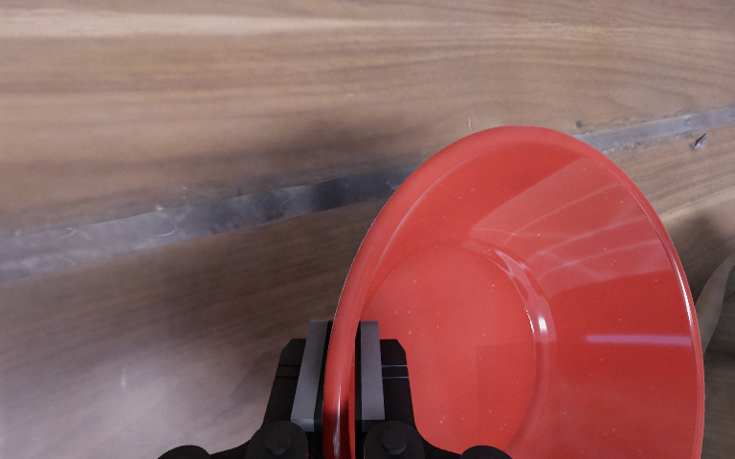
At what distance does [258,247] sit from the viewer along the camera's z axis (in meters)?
0.250

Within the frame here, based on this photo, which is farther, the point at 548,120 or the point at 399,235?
the point at 548,120

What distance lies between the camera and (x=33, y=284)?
0.202 meters

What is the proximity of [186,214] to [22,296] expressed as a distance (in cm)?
7.4

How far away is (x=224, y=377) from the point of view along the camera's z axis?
236 mm

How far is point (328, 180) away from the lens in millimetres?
273

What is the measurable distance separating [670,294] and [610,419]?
2.22 inches

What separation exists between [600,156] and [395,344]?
100mm

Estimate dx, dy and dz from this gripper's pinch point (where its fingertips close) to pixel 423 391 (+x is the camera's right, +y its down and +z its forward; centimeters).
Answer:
(2.8, 2.5, 4.8)

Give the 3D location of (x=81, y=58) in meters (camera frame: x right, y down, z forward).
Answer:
(-0.131, -0.078, 0.219)

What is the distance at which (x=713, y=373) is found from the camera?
39.0cm

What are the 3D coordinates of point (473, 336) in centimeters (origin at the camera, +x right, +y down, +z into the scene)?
(4.4, 4.4, 19.8)

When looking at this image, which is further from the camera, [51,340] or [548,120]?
[548,120]

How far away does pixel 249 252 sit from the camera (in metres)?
0.247

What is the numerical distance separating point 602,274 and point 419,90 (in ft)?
0.554

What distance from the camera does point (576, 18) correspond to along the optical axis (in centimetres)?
39.7

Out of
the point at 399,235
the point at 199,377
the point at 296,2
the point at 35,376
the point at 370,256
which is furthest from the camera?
the point at 296,2

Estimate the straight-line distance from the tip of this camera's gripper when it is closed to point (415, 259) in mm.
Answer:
64

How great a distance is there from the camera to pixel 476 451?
0.315 feet

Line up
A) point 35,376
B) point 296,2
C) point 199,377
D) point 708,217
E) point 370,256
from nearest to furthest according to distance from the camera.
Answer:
point 370,256
point 35,376
point 199,377
point 296,2
point 708,217

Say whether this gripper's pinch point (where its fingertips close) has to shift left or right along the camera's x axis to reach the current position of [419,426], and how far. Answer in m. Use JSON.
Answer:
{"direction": "right", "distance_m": 0.026}

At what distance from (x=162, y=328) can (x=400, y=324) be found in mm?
117

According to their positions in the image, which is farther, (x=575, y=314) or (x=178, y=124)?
(x=178, y=124)

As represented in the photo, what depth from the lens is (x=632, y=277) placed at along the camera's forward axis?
0.194 m

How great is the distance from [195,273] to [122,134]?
7.3 cm

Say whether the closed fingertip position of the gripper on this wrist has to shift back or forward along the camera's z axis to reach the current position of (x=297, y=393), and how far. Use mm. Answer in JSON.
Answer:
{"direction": "back", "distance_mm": 25}

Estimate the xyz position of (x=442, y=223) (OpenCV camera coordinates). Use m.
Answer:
(0.029, -0.002, 0.186)
